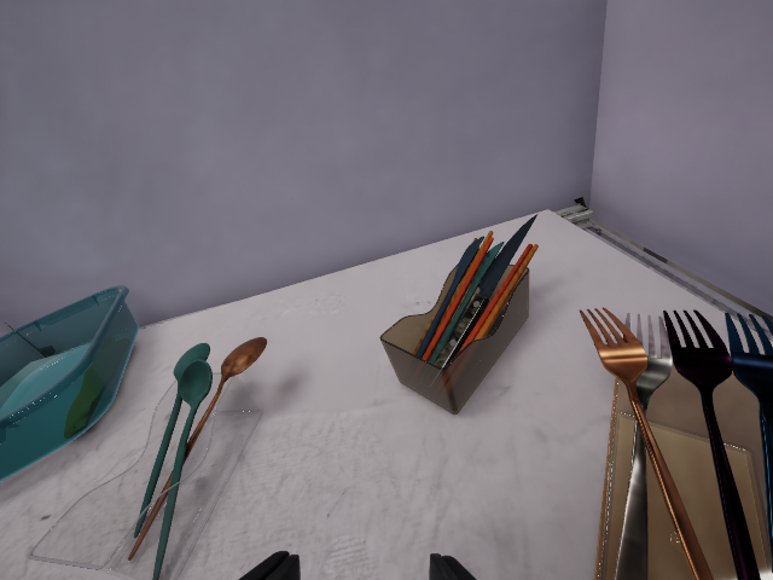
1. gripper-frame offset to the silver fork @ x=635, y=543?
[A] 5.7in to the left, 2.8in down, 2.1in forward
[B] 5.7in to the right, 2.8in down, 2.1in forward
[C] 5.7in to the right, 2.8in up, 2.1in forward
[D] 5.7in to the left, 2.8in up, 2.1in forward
[B] 5.7in to the right, 2.8in down, 2.1in forward
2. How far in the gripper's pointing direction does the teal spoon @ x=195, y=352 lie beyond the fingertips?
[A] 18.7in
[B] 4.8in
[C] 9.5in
[C] 9.5in
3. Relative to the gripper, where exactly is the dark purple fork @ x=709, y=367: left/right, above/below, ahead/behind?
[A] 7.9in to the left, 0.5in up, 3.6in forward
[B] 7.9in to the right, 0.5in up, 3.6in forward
[B] 7.9in to the right, 0.5in up, 3.6in forward
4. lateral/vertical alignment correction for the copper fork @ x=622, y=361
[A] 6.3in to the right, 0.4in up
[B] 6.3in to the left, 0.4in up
[A] 6.3in to the right, 0.4in up
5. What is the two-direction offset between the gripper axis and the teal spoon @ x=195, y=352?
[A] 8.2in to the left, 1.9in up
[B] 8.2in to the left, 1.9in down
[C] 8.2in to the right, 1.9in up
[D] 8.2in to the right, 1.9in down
[B] 8.2in to the left, 1.9in down
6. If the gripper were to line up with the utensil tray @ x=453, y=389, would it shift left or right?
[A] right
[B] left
[A] right
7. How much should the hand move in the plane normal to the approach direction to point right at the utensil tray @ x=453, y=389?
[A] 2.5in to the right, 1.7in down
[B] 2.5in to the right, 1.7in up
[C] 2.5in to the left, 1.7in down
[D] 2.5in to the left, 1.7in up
[A] 2.5in to the right, 1.7in down
